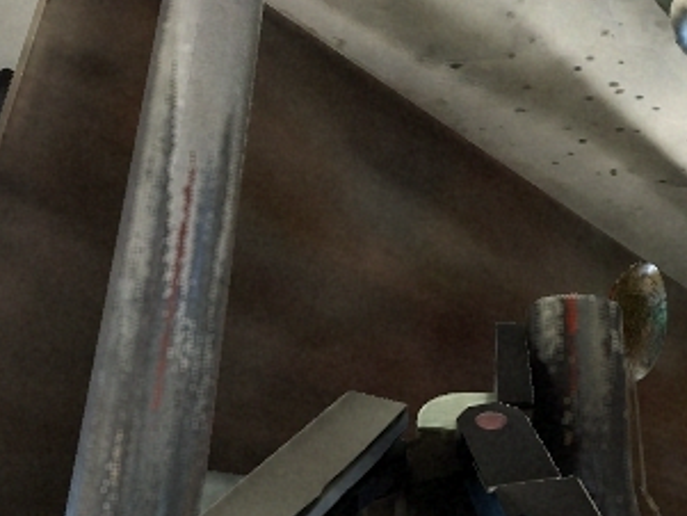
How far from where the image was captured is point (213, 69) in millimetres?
207

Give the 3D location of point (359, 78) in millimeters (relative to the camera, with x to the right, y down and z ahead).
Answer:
(7, -63, 298)

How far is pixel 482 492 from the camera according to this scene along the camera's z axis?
108mm

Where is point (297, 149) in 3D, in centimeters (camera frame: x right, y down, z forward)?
(-1.2, -3.4, 27.0)

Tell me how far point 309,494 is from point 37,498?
11.3 cm

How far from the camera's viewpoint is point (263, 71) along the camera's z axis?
10.50 inches

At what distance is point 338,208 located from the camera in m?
0.28

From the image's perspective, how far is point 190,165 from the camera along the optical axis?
19.7 centimetres

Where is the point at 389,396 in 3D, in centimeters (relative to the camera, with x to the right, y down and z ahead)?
(1.6, 4.4, 27.6)

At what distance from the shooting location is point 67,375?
206 mm

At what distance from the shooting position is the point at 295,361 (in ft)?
0.83

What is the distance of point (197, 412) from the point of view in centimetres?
18.0

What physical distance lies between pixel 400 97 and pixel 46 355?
16.0 cm

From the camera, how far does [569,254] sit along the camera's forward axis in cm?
37.8
